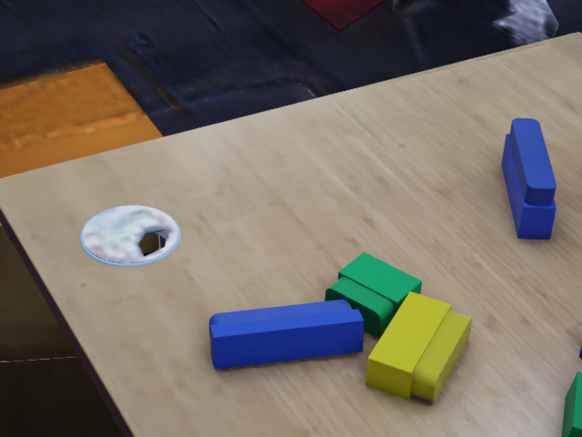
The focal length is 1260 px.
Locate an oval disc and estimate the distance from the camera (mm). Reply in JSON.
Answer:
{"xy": [109, 235], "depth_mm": 1182}

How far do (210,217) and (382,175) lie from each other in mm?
189

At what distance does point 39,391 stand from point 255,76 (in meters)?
1.436

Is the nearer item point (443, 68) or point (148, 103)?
point (443, 68)

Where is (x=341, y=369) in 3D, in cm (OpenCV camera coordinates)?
(4.2, 12.6, 105.0)

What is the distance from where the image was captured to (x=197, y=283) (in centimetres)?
113.4

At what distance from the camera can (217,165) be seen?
128.7cm

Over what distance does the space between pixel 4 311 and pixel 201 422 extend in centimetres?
104.7

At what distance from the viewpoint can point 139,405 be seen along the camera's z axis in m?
1.009

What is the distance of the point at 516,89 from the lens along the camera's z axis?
142.9 centimetres

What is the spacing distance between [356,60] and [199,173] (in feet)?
5.998

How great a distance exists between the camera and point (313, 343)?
1.049m

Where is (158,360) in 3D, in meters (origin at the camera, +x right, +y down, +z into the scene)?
(-0.111, 0.119, 1.051)

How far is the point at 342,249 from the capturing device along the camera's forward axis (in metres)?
1.181

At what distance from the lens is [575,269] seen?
116.8 centimetres

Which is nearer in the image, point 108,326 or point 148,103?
point 108,326

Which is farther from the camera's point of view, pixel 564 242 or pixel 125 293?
pixel 564 242

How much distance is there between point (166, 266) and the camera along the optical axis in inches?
45.36
